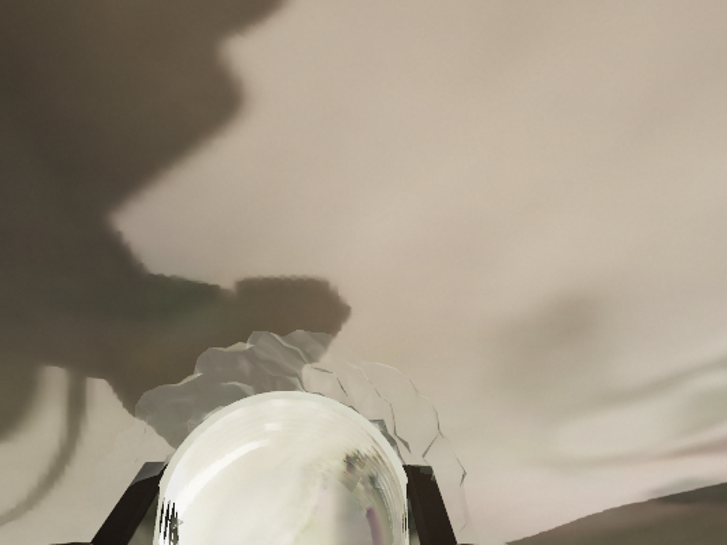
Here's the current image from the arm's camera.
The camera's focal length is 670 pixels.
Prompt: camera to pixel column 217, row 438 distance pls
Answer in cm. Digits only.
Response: 15.6

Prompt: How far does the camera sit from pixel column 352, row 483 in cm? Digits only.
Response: 19.1

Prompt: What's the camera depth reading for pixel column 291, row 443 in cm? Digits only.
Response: 18.3

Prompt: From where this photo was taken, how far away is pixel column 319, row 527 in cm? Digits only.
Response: 19.2

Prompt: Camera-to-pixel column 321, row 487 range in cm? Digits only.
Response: 19.8

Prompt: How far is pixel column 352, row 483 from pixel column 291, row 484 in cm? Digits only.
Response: 1.9

